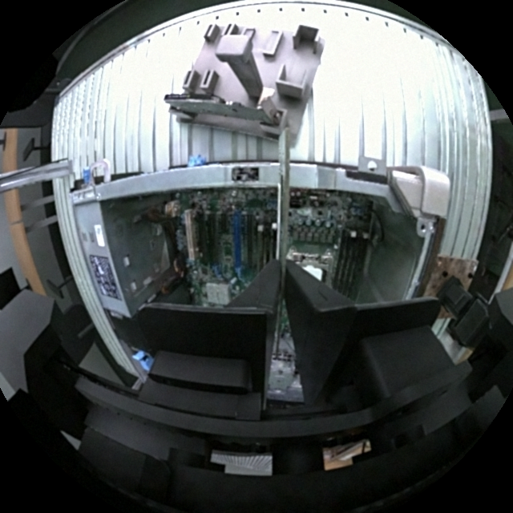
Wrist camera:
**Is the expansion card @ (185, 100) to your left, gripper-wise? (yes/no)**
yes

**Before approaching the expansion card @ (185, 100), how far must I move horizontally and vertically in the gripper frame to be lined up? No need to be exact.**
The gripper should go 4 in to the left and 6 in up.

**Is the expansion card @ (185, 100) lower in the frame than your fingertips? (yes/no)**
No.

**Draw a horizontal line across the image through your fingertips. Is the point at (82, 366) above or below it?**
In the image, the point at (82, 366) is below the fingertips.

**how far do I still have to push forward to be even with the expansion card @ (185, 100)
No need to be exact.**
6 in along the approach axis.

